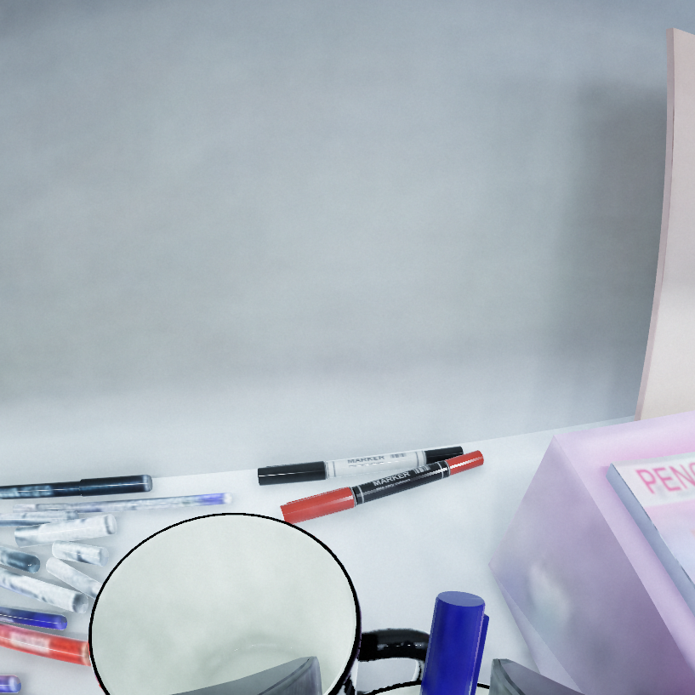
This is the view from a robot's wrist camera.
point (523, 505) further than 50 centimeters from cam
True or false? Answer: False.
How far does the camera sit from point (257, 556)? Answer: 18.9 centimeters.
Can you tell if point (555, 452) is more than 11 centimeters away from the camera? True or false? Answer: True.
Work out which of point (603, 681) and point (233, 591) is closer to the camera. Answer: Point (603, 681).
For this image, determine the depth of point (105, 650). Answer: 13.5 centimeters.
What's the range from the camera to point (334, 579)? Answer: 16.4 centimeters.
